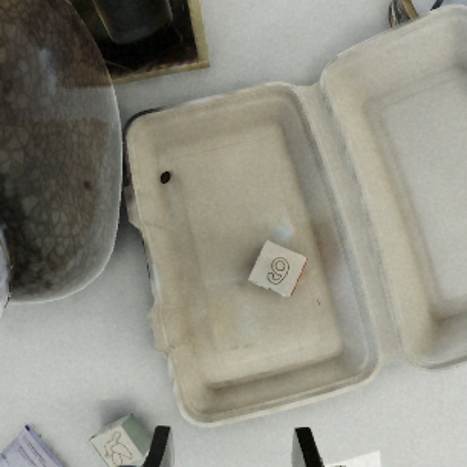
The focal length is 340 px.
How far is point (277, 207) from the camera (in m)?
0.261
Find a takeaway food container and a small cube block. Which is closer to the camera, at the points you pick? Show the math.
Takeaway food container: pixel (432, 114), depth ≈ 24.4 cm
Small cube block: pixel (279, 261), depth ≈ 22.1 cm
Depths: 22.1 < 24.4
Closer to the camera: small cube block
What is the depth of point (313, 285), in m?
0.245
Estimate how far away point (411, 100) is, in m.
0.255
